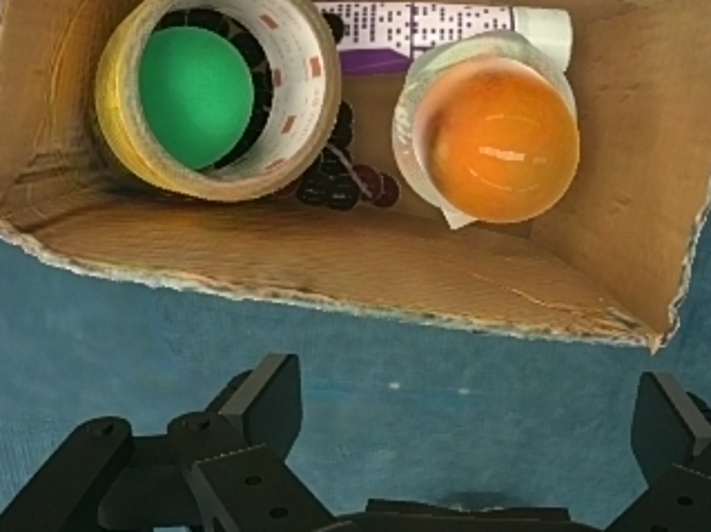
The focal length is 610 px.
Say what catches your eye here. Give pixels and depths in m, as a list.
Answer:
- jelly cup (513, 112): 0.226 m
- tape roll (295, 21): 0.229 m

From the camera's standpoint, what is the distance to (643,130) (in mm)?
214

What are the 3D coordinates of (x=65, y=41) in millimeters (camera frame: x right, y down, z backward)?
(-110, -84, -202)

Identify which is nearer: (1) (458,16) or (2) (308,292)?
(2) (308,292)

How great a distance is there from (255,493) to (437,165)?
190 millimetres

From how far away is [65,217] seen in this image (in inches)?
8.27

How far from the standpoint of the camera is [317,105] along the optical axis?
0.239 m

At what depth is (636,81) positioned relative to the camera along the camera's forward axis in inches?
8.85

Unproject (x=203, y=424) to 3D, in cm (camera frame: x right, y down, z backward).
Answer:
(-2.8, 2.8, -10.7)

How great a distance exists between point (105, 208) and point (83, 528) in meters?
0.169

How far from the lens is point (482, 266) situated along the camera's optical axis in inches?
9.43

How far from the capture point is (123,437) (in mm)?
104

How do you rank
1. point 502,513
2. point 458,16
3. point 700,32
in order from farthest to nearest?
point 458,16 > point 700,32 > point 502,513

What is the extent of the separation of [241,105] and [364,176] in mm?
76

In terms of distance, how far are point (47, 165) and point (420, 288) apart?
149mm

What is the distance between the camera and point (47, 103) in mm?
204

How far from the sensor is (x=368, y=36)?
0.285 metres

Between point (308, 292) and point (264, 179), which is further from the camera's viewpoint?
point (264, 179)
